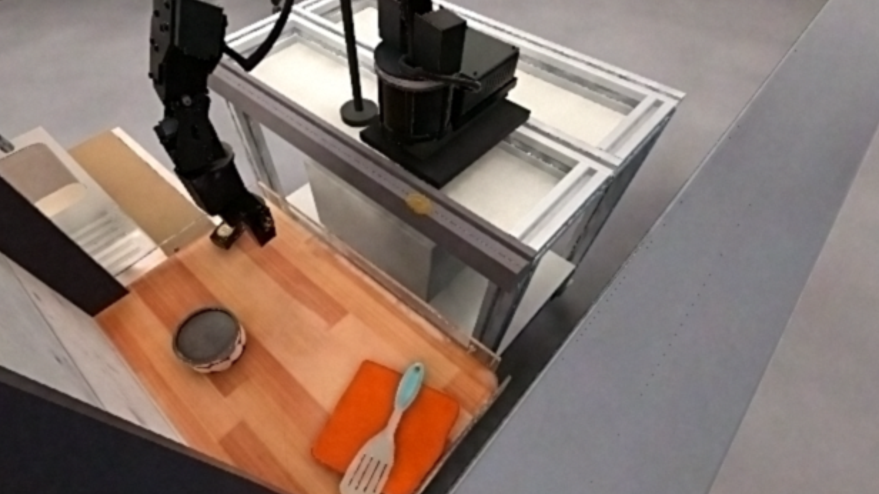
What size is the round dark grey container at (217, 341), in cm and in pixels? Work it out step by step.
Real size: about 7.1 cm
Edge pixels: (190, 312), (227, 368)
Size in pixels = sqrt((227 - 190)^2 + (368 - 312)^2) = 67 px
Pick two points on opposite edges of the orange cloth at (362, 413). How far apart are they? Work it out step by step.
Real size: about 10.6 cm
Edge pixels: (331, 468), (388, 368)
Size in pixels = sqrt((388 - 331)^2 + (468 - 368)^2) = 115 px
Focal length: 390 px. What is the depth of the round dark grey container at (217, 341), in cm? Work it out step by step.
Distance = focal length * real size / size in pixels = 390 * 7.1 / 67 = 41.3 cm
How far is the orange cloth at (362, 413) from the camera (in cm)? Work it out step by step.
Distance = focal length * real size / size in pixels = 390 * 10.6 / 115 = 35.9 cm
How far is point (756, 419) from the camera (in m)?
0.890
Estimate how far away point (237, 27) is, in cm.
189.8
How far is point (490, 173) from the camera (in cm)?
55.1
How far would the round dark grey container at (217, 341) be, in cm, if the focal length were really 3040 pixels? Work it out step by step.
Distance = focal length * real size / size in pixels = 3040 * 7.1 / 67 = 322.1 cm
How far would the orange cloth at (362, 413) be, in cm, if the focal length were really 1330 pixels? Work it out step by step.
Distance = focal length * real size / size in pixels = 1330 * 10.6 / 115 = 122.6 cm
